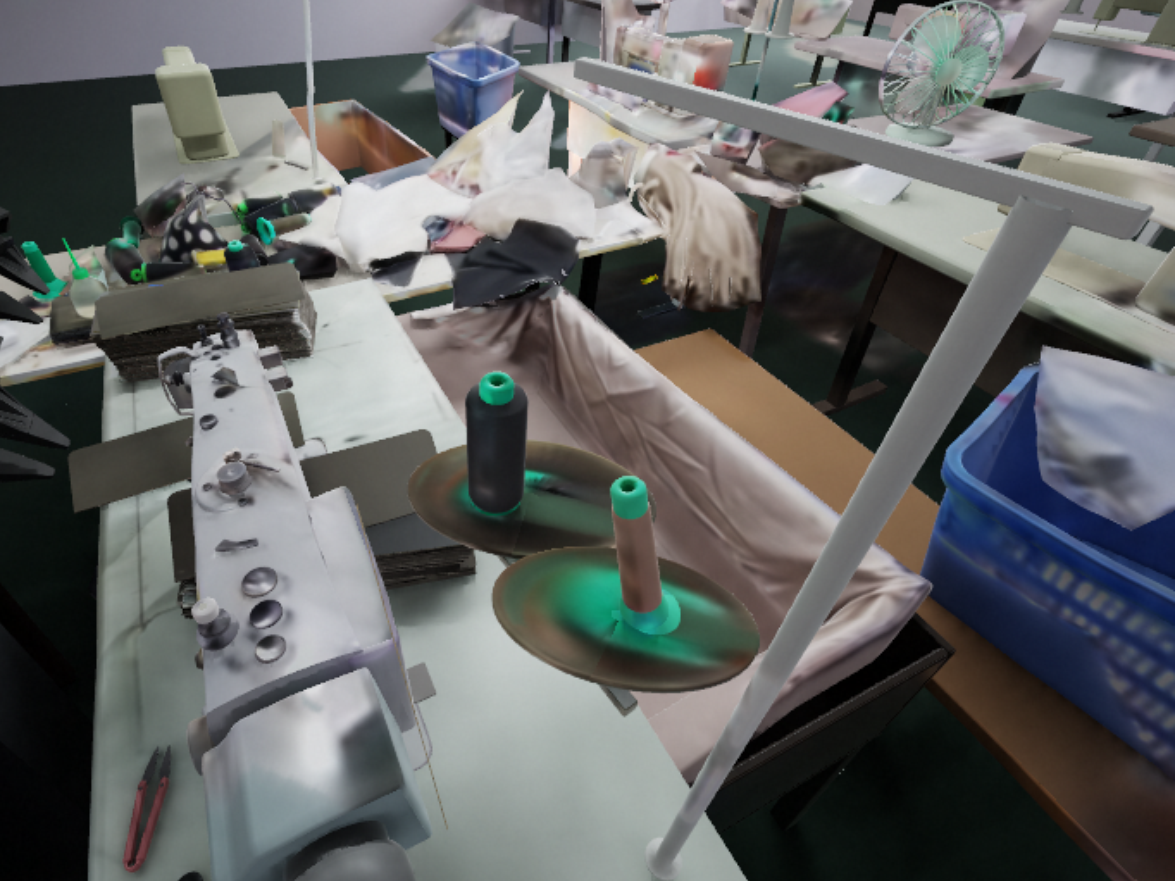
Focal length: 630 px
Prompt: Please work out how wide the black thread cone at x=486, y=402 is. [centimeters]
Response: Edge to edge, the black thread cone at x=486, y=402 spans 4.4 centimetres.

Prompt: Farther one, the thread stand at x=1038, y=200 or the white sewing machine at x=285, y=778?
Response: Looking at the thread stand at x=1038, y=200 and the white sewing machine at x=285, y=778, the one further back is the white sewing machine.

Prompt: The black thread cone at x=486, y=402 — depth in centimeters?
Response: The distance from the camera to the black thread cone at x=486, y=402 is 45.3 centimetres.

